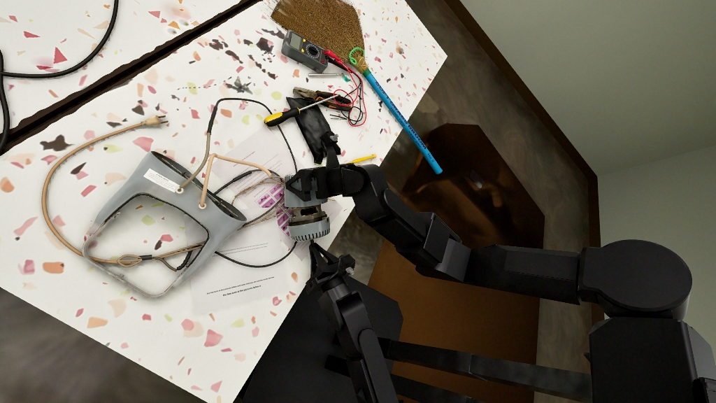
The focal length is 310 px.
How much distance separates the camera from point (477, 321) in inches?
85.17

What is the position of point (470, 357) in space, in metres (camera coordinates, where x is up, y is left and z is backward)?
(-0.387, -0.280, -0.761)

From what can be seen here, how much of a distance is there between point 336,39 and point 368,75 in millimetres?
151

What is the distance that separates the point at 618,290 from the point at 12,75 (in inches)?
41.98

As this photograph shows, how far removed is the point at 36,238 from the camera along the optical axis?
502 mm

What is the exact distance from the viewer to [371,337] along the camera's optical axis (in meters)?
0.62

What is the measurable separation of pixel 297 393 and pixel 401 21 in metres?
1.51

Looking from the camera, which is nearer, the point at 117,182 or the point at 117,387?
the point at 117,182

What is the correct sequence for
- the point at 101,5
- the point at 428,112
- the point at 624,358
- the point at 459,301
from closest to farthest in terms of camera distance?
the point at 624,358 → the point at 101,5 → the point at 459,301 → the point at 428,112

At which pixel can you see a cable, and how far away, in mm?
(77, 66), 586 mm

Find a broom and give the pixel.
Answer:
[303, 17]

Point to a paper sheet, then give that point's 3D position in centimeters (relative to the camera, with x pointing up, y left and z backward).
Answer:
(226, 286), at (-17.8, 27.4, -64.3)

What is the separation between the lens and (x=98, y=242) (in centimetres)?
54.5

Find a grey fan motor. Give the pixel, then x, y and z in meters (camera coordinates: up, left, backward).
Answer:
[301, 219], at (-0.040, 0.126, -0.690)

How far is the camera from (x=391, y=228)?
633 mm

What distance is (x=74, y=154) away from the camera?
1.825 ft

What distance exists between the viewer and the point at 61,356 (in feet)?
3.24

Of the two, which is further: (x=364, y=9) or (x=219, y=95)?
(x=364, y=9)

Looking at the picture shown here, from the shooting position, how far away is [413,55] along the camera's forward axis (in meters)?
1.25

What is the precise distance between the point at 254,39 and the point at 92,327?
74.3 cm

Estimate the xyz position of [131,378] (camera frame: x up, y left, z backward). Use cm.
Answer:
(-61.6, 78.6, -106.7)

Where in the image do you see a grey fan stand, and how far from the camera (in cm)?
[161,178], 55.7 cm
